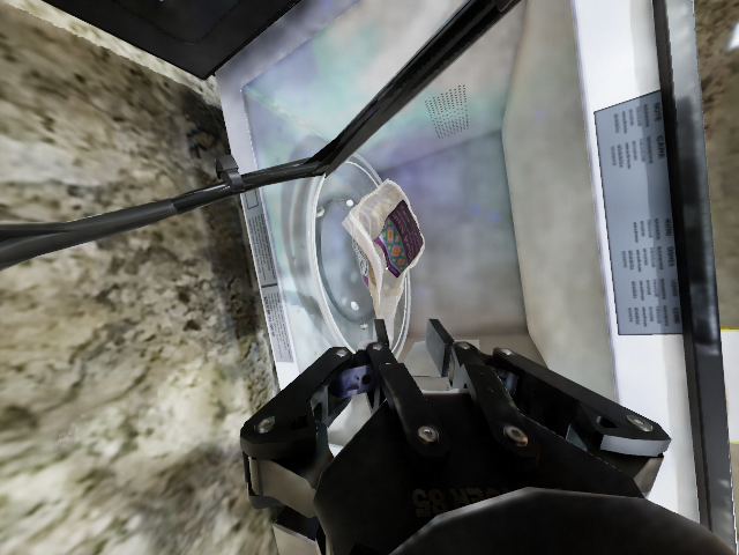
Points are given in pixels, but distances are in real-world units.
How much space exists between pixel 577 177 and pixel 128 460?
308 mm

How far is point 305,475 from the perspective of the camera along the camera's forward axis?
64 mm

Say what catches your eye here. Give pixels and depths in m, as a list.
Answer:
- snack mix bag (390, 220): 0.279 m

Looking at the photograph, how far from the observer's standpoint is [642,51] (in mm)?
97

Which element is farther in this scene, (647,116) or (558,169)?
(558,169)

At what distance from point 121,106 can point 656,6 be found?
0.293m

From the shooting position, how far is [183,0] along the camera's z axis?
131 millimetres

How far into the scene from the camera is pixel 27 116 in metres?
0.127

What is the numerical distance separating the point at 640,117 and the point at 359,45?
0.586 ft

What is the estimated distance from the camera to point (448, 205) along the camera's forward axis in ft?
1.317

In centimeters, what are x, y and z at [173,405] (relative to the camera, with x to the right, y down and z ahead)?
(-13.8, 9.0, 16.6)

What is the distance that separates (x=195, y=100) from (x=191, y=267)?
152mm

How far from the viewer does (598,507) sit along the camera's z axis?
0.108 ft

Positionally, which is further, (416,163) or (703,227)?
(416,163)

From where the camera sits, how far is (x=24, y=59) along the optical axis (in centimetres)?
12.9

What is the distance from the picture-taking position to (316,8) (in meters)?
0.153

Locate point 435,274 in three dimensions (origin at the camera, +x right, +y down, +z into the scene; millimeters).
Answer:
(120, -5, 426)
